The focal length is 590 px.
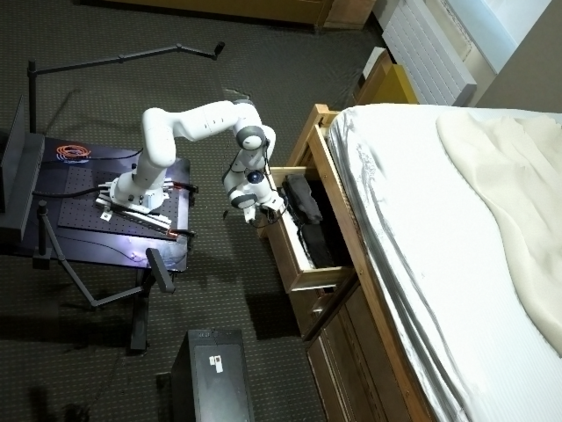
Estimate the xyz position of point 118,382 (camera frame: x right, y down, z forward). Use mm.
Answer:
(-750, 791, 2724)

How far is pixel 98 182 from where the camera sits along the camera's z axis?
2.437m

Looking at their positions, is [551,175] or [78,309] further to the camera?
[78,309]

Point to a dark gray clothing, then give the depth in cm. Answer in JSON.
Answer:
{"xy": [294, 184], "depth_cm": 289.1}

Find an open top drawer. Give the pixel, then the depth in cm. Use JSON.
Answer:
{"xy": [285, 243], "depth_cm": 262.6}

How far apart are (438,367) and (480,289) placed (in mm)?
324

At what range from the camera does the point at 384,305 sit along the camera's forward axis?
226.9 cm

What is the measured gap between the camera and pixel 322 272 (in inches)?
102.32

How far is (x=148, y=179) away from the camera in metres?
2.234

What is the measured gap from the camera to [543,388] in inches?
75.48

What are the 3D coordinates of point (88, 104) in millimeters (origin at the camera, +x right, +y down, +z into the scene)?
(-1217, -674, 3735)

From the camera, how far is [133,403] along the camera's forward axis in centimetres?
268.8

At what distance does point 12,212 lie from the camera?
214.8cm

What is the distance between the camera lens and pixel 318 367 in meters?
2.980

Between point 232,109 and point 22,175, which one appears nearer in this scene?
point 232,109

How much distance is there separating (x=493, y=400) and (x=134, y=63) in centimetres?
323.3

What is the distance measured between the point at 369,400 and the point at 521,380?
801mm

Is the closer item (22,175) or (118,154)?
(22,175)

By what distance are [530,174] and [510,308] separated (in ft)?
2.221
